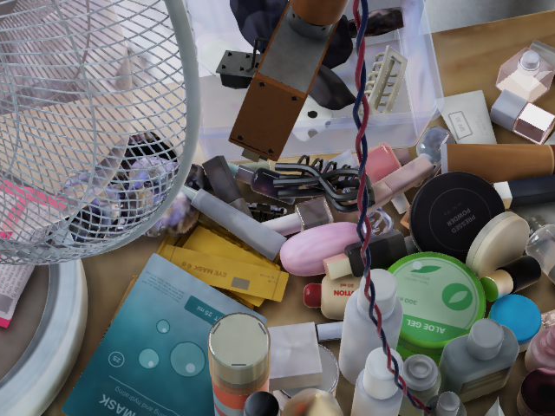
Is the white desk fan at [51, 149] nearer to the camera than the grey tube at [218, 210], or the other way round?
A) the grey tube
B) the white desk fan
B
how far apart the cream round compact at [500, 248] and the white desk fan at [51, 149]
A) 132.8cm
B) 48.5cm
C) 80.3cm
B
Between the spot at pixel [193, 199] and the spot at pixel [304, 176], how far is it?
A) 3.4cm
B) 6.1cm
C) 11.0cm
C
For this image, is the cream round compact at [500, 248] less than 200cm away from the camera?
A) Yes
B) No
A
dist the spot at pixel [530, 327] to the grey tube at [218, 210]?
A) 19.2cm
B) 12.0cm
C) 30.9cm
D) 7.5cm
C
